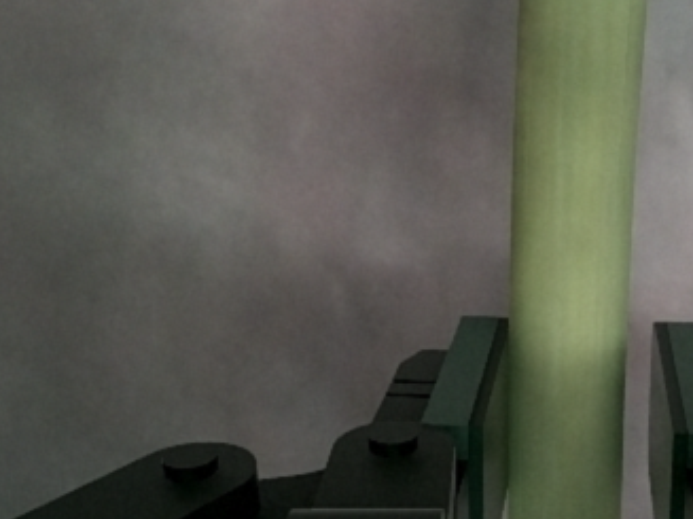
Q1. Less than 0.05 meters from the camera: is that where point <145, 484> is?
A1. no

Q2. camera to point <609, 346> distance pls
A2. 0.140 meters

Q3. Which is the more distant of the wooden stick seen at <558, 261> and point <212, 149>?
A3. point <212, 149>

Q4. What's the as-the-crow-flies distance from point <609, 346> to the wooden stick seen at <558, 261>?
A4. 0.013 meters

